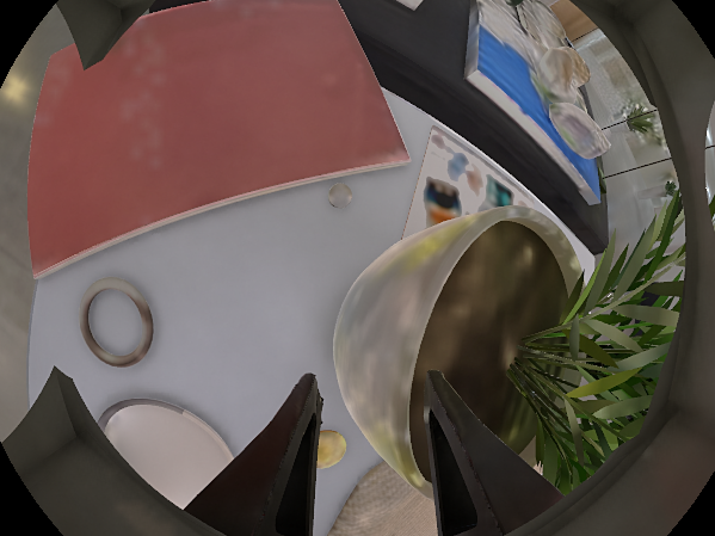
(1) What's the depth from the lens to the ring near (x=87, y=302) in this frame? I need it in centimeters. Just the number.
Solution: 14.9
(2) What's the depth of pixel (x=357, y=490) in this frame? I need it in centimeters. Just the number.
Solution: 22.8
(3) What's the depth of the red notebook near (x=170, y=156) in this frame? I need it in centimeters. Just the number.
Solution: 17.7
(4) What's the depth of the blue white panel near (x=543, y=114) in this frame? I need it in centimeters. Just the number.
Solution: 41.3
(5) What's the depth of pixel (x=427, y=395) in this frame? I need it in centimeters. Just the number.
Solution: 9.1
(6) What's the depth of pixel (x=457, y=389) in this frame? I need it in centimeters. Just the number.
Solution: 12.4
